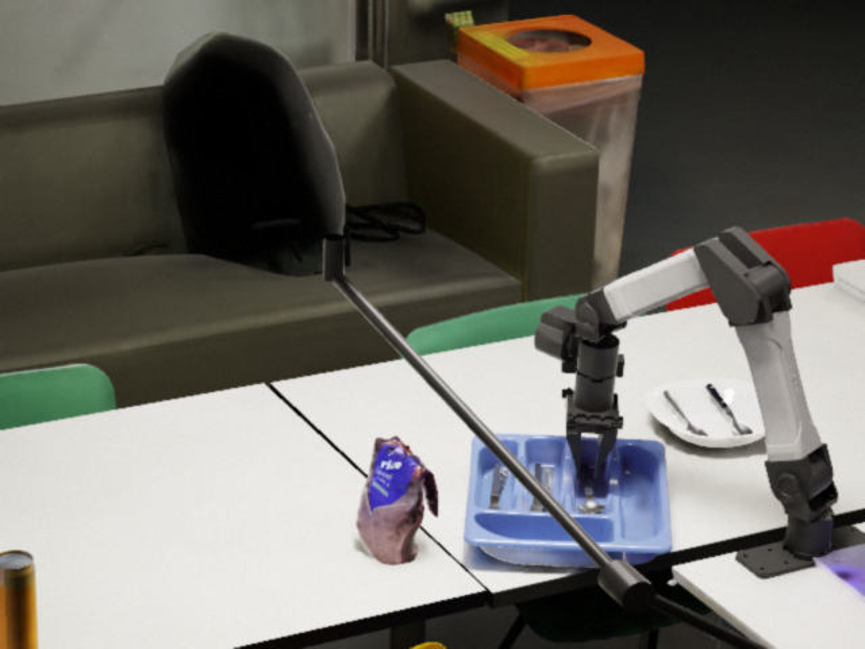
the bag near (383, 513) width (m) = 0.1
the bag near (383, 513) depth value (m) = 3.5
